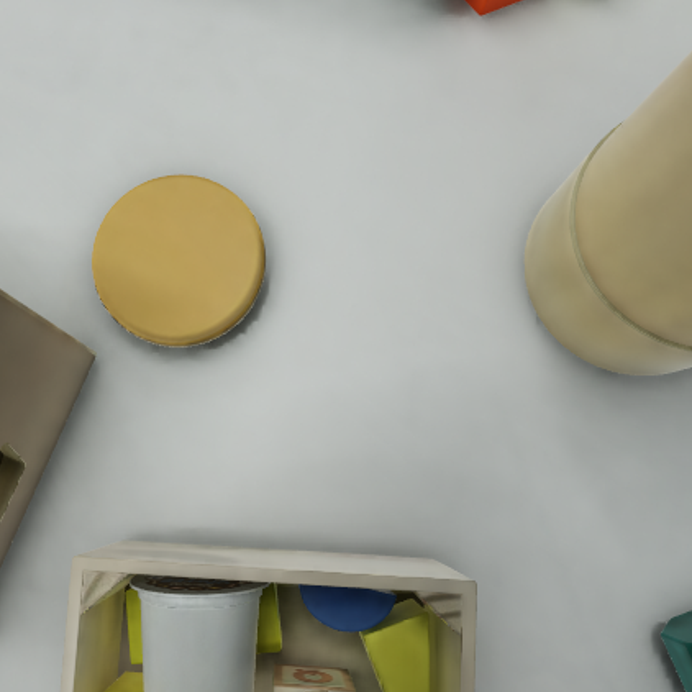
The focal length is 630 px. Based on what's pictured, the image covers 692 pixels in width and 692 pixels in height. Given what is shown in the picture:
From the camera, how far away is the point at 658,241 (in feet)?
0.663

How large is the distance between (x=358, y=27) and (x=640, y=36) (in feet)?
0.411

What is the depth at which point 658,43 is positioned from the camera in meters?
0.320

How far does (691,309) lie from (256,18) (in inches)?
8.88

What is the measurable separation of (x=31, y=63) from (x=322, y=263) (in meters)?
0.170

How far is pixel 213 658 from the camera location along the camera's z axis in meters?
0.191

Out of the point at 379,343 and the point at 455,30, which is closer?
the point at 379,343

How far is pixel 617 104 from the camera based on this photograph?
12.28 inches

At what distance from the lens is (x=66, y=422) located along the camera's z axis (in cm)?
25.9

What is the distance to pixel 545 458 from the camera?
27.5cm

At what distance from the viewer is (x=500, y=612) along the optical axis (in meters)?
0.260

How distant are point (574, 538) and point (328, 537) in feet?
0.329

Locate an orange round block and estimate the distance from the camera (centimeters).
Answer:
(192, 266), 26.1 centimeters

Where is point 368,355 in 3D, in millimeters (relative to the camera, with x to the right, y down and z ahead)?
(8, 5, 278)

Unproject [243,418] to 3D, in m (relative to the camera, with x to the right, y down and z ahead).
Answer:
(-0.045, 0.032, 0.267)

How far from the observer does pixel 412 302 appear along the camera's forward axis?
0.284m

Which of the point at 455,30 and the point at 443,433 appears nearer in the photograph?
the point at 443,433

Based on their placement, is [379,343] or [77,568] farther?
[379,343]
